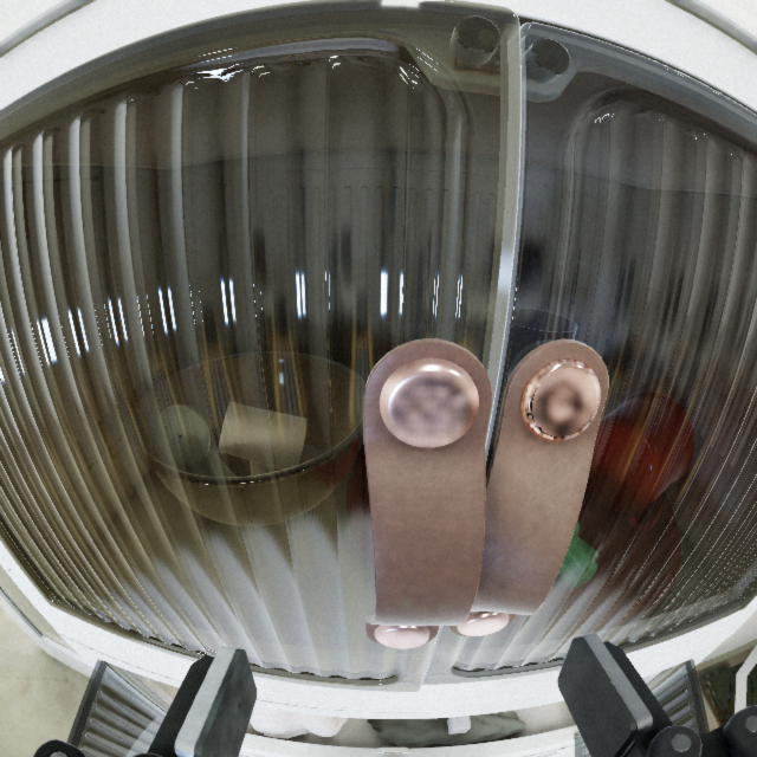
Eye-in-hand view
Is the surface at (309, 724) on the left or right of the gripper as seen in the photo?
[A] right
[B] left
B

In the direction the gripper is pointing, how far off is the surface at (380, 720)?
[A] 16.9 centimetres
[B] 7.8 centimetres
A

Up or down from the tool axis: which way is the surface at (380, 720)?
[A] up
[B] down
B

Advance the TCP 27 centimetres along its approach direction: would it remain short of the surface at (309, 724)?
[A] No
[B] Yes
A

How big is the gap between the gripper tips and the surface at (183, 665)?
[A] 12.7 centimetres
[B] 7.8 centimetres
A

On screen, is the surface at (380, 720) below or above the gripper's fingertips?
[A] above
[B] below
B

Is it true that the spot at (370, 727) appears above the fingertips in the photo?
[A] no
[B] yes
A

